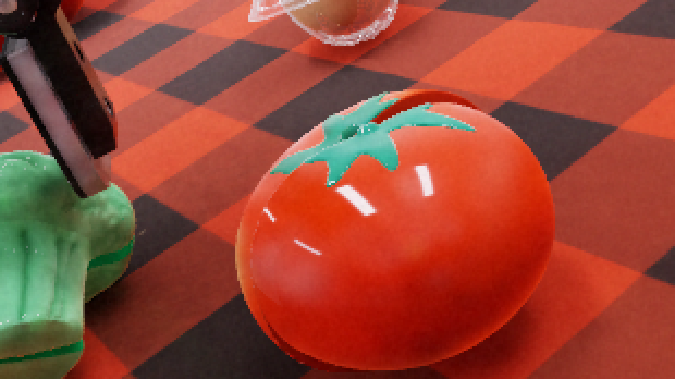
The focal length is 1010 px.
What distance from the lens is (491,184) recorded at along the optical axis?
0.166 meters

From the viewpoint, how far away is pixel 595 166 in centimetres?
22.7

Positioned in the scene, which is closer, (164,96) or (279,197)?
(279,197)

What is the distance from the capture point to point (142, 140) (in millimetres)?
345

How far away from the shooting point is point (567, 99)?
10.20 inches

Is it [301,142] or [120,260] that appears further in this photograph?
[120,260]

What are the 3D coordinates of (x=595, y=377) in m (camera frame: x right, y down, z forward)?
(0.044, 0.032, 0.172)

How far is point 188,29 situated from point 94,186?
236 mm

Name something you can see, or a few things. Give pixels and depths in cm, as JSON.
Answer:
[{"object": "red tomato", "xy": [356, 229], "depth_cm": 16.1}]

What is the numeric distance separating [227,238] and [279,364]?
0.061m

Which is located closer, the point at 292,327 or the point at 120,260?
the point at 292,327

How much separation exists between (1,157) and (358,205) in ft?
0.349

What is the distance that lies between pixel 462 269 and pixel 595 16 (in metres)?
0.159

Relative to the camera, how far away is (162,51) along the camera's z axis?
0.426 metres

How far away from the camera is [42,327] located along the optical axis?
216mm

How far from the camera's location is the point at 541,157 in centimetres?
23.9

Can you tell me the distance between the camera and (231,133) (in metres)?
0.321

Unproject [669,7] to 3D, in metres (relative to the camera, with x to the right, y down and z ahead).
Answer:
(0.094, -0.051, 0.282)
